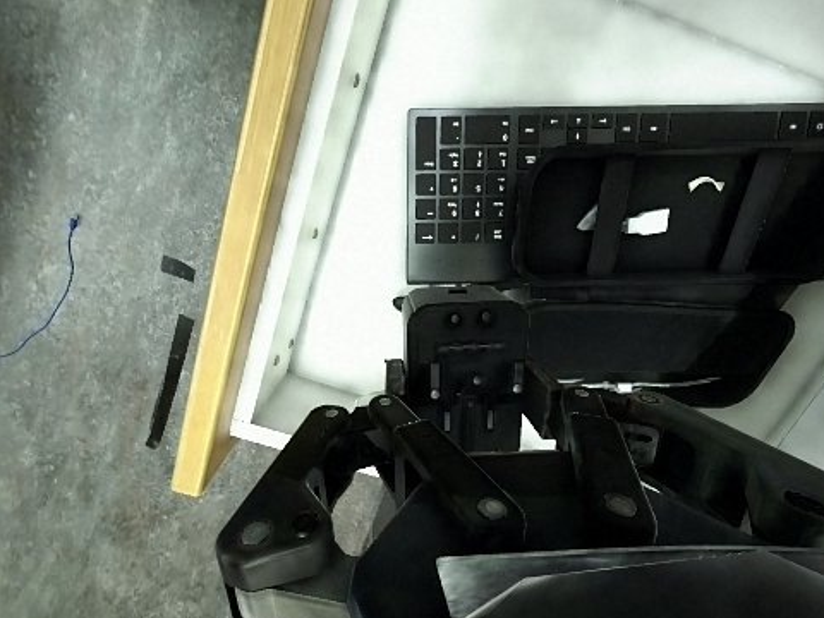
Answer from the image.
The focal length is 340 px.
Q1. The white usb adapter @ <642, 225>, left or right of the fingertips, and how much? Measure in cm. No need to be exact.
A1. 16 centimeters to the right

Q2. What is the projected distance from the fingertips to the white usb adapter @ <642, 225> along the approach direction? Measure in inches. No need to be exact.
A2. about 5 inches

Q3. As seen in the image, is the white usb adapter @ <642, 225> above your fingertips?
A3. yes

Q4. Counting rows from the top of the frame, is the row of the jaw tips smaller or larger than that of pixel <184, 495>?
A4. smaller

